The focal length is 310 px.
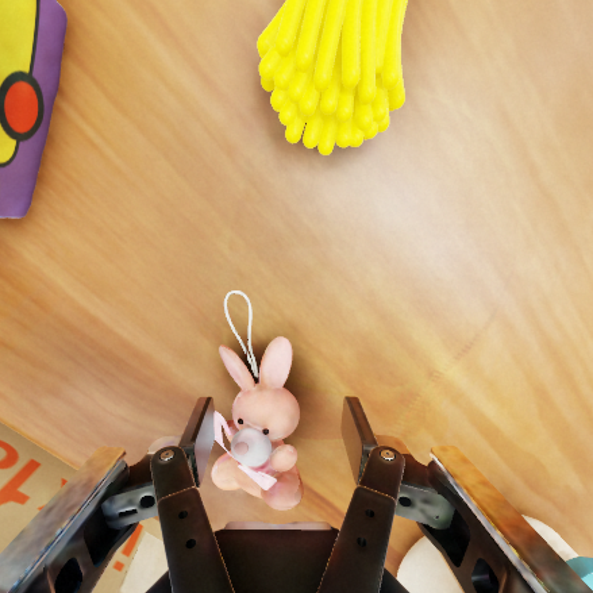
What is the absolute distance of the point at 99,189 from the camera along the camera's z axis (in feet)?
0.451

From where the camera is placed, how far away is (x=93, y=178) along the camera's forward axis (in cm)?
13.7

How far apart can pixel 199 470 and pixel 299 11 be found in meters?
0.159

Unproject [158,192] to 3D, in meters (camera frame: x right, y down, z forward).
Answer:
(-0.059, -0.041, 0.140)

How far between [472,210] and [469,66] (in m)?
0.052

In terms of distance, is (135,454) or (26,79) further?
(135,454)

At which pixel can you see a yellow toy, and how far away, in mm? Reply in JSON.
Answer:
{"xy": [346, 30], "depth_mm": 114}

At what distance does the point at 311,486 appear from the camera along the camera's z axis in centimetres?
17.9

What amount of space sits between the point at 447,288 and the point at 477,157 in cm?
5.5

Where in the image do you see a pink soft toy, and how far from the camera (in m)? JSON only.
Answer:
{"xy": [277, 477], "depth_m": 0.137}

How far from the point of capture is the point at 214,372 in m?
0.158

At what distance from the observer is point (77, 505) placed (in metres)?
0.074

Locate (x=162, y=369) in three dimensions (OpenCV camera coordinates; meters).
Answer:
(-0.071, 0.041, 0.155)

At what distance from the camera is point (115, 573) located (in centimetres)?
16.2

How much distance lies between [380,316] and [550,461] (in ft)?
0.494

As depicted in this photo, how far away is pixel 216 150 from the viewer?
13.9 centimetres

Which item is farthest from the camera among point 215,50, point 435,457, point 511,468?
point 511,468

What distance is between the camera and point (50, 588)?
5.8 cm
